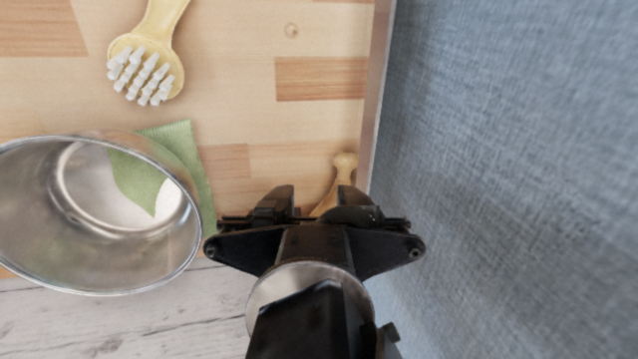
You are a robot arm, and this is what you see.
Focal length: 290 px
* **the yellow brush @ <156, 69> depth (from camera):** 16.3 cm
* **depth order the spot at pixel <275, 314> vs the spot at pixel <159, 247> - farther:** The spot at pixel <159, 247>
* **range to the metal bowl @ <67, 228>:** 20.2 cm
